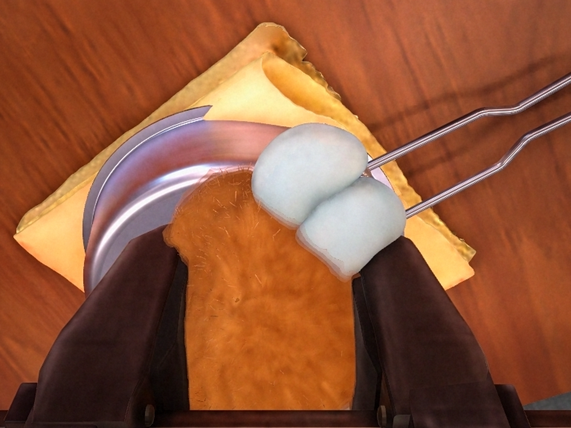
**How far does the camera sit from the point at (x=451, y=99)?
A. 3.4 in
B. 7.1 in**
B

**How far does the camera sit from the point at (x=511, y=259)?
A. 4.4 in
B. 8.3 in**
B

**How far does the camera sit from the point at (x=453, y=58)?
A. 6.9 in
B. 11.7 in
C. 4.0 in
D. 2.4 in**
A

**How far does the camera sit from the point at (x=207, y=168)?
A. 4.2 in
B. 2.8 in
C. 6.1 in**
C

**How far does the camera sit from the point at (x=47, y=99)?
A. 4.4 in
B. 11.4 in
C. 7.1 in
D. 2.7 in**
C

